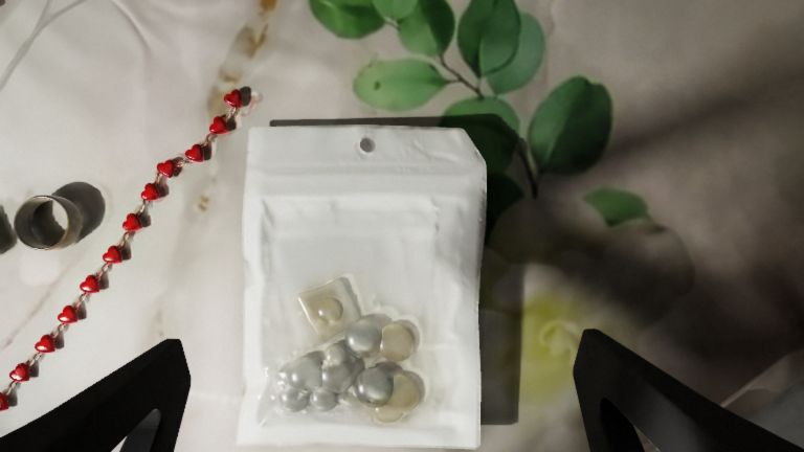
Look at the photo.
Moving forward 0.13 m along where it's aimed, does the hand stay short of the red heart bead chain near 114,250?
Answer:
No
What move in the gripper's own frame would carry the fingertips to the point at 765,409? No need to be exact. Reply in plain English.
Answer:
The fingertips will meet the point at 765,409 after a gripper-frame move of 0.18 m right, 0.12 m down and 0.08 m forward.
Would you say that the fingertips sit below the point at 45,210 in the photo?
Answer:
Yes.
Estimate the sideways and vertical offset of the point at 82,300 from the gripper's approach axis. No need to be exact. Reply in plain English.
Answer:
Aligning the claw with the point at 82,300 in the gripper's own frame takes 0.10 m left and 0.02 m down.
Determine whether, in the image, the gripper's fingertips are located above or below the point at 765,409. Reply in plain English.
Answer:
In the image, the gripper's fingertips are above the point at 765,409.
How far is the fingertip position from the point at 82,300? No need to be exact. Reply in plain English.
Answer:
Roughly 0.11 m.
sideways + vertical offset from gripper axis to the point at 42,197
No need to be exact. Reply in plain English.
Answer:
The offset is 0.11 m left and 0.01 m up.
